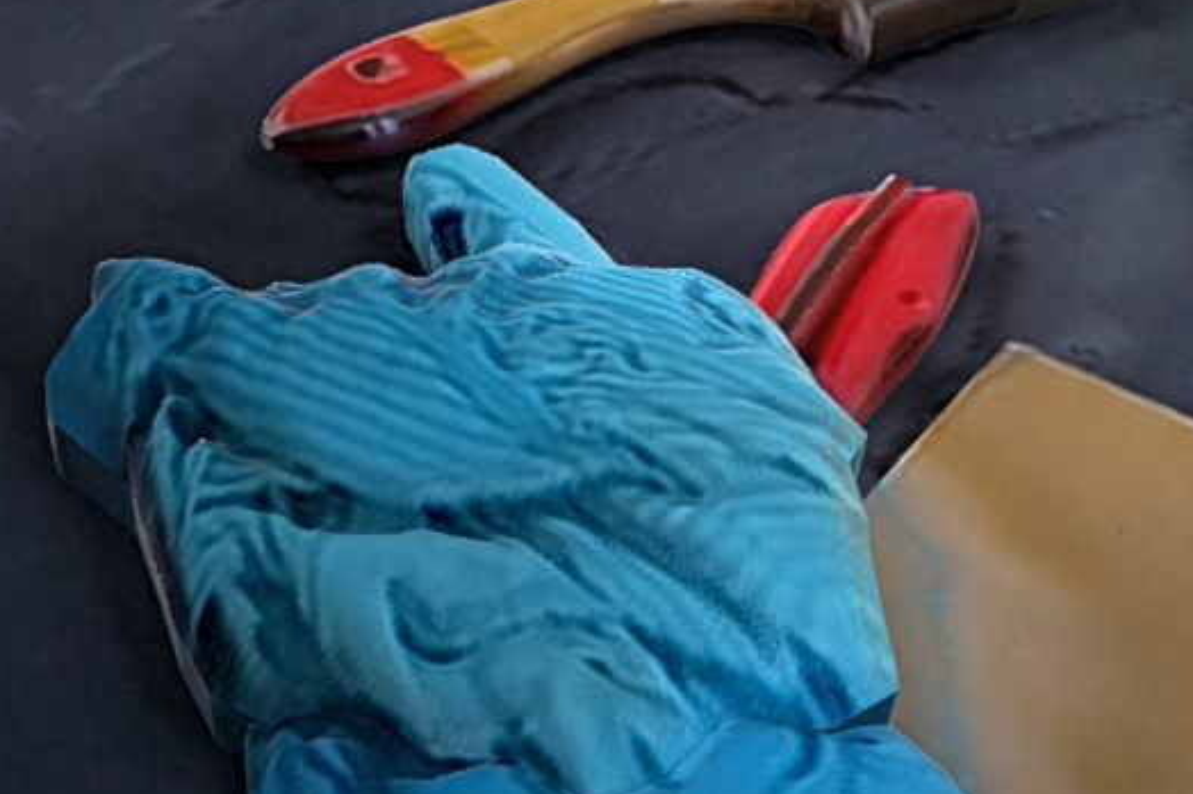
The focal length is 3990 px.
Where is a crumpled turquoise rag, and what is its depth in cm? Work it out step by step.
Location: (476, 549)
Edge pixels: (154, 584), (821, 390)
Apparent size = √((821 - 154)² + (584 - 390)²) = 695 px
Physical size ≈ 11.9 cm
Depth = focal length · physical size / apparent size = 3990 · 11.9 / 695 = 68.3 cm
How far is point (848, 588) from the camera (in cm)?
65.3
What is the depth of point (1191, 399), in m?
0.741
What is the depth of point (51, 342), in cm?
73.4
